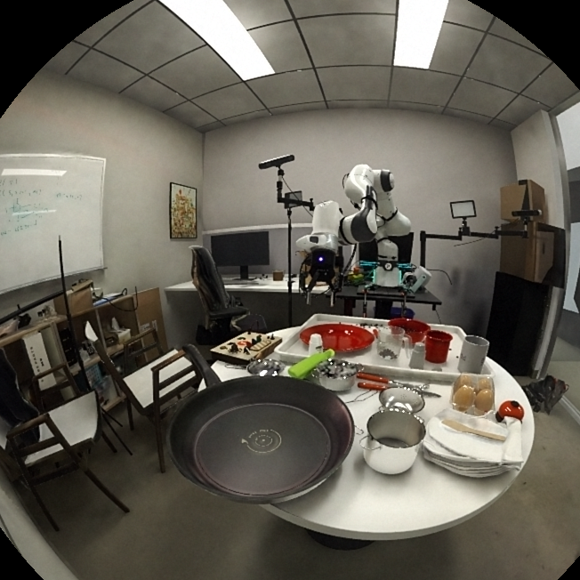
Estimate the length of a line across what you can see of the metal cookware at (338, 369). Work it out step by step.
Real span ≈ 9.8 cm
Edge pixels: (316, 369), (356, 369)
Span in pixels = 356 - 316 = 40 px
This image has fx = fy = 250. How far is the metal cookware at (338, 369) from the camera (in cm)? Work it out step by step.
Depth = focal length × real span / span in pixels = 250 × 9.8 / 40 = 61.2 cm
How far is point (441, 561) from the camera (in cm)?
53.7
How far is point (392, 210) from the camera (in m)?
1.115
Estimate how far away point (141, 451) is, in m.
1.131
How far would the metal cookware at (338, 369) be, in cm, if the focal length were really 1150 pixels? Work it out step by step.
Depth = focal length × real span / span in pixels = 1150 × 9.8 / 40 = 281.8 cm
